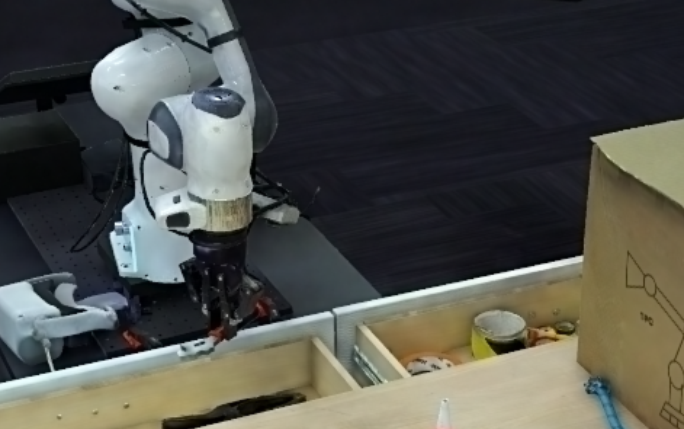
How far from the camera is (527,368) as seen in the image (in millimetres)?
2173

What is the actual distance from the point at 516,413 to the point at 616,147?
0.367 meters

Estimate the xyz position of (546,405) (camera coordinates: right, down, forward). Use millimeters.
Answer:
(268, 249, 2090)

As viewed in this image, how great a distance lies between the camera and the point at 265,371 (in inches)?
94.01

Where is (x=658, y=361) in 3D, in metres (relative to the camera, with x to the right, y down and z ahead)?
(0.394, 0.183, 1.987)

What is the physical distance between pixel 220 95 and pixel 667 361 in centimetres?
66.7

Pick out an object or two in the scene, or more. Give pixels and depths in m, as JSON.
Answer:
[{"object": "headset", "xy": [47, 322], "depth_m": 2.374}, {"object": "blue cord", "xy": [594, 389], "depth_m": 2.106}]

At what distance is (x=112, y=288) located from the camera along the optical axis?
2.600 meters

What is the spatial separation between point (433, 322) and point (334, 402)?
1.367 feet

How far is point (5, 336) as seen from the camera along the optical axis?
7.991ft

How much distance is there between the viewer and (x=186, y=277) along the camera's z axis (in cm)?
223.7

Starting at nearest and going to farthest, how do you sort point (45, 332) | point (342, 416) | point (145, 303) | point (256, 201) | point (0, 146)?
point (342, 416)
point (256, 201)
point (45, 332)
point (145, 303)
point (0, 146)

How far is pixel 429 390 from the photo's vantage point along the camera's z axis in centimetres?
212.5

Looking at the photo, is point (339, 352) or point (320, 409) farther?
point (339, 352)

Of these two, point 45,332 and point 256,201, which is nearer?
point 256,201

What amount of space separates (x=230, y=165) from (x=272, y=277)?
583mm

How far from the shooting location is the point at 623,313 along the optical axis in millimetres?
2044

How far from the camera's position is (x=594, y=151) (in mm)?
2040
